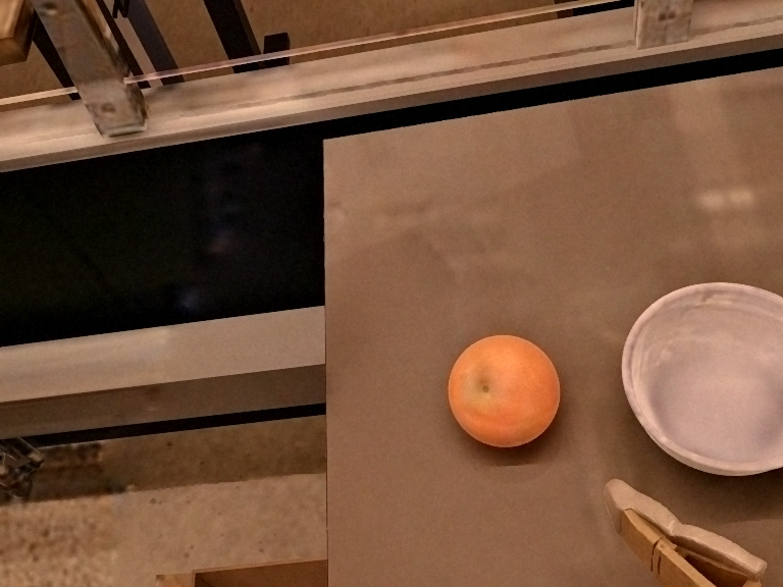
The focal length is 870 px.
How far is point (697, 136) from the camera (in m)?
0.720
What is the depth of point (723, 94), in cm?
73.9
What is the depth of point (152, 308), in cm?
122.3
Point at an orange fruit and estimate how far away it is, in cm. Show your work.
Pixel: (508, 388)
Edges: (504, 335), (504, 447)
Size in pixels = 447 - 335 = 112 px
Real size ~ 7.3 cm
Depth = focal length * real size / size in pixels = 870 * 7.3 / 112 = 56.7 cm
